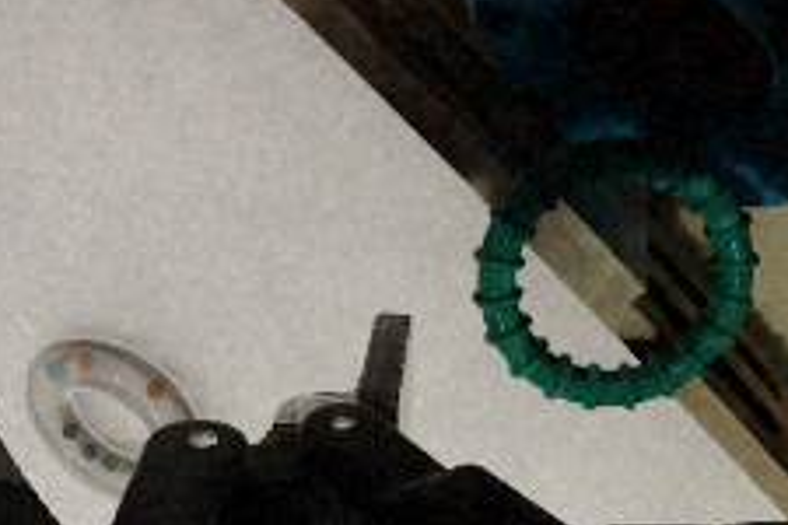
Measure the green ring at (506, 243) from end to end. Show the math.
Real span ≈ 6.0 cm
Edges: (501, 350), (731, 189)
Apparent span = sqrt((731 - 501)^2 + (350 - 189)^2) = 281 px
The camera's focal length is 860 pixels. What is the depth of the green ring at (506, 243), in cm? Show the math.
Distance from the camera = focal length * real span / apparent span = 860 * 6.0 / 281 = 18.4 cm
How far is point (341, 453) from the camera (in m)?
0.11
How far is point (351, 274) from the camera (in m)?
0.27
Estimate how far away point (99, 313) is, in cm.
31.0
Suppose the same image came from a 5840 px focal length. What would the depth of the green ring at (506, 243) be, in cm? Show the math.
Distance from the camera = focal length * real span / apparent span = 5840 * 6.0 / 281 = 124.7 cm
